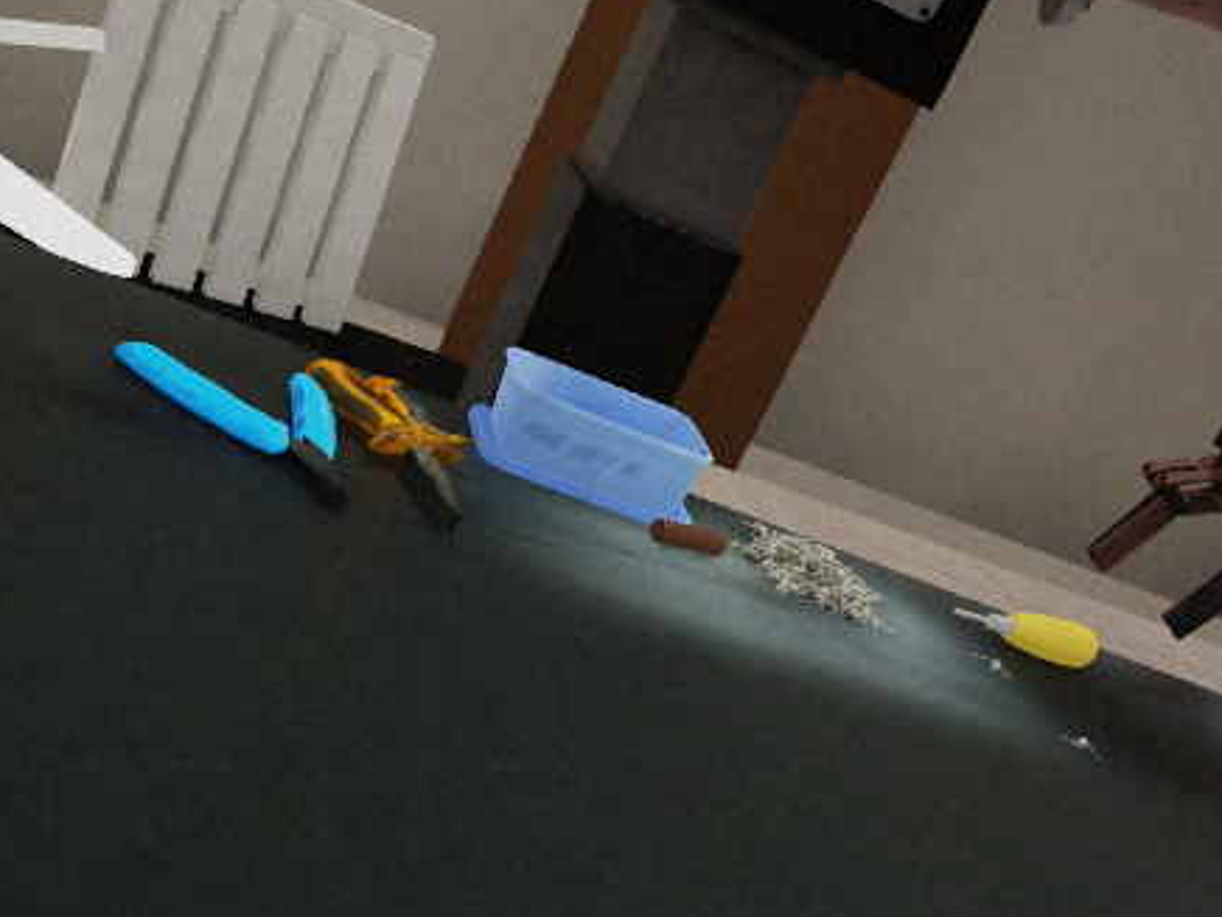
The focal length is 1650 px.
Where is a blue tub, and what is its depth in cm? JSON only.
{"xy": [531, 399], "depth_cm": 80.7}
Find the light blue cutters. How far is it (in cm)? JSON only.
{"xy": [320, 436], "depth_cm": 71.2}
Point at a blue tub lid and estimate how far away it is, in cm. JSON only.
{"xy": [480, 427], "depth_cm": 83.4}
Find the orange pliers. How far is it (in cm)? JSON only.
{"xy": [393, 419], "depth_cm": 75.2}
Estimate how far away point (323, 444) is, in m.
0.707
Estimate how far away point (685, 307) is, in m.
1.307
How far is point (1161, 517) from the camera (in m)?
1.043
